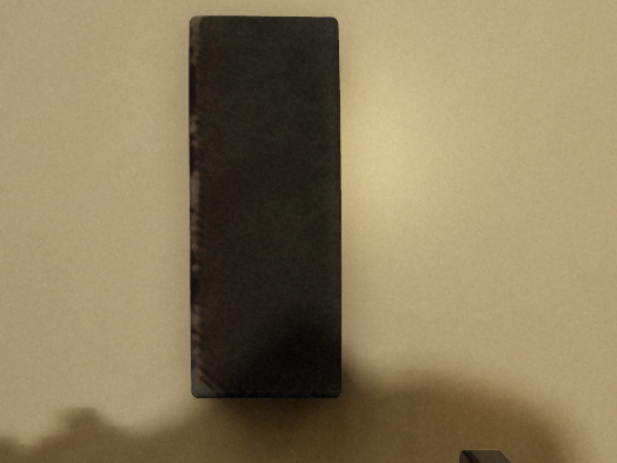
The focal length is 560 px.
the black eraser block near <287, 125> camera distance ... 182 mm
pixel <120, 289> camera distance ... 208 mm
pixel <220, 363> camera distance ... 180 mm
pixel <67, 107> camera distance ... 210 mm
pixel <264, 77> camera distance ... 182 mm
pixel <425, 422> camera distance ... 209 mm
